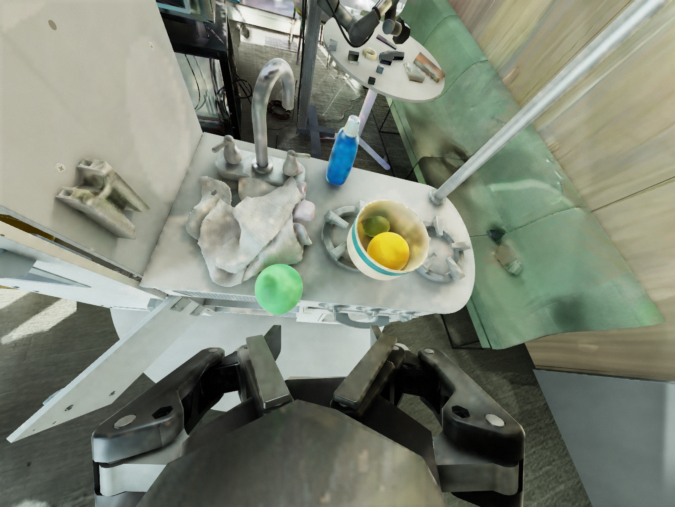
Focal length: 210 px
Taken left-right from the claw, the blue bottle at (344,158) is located 2.2 cm to the right.
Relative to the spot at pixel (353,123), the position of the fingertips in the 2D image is lower.
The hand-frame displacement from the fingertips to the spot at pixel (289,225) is 6.3 cm to the left, 10.4 cm up and 14.8 cm forward.
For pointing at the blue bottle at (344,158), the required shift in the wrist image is up.
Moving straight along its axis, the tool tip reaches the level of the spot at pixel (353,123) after 16.5 cm.
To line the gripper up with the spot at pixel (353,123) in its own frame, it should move 3.5 cm to the right and 26.6 cm up.
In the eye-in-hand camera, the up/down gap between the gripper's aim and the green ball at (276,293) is 1.3 cm up.
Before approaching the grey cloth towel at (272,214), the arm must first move 8.9 cm to the left and 12.1 cm up.
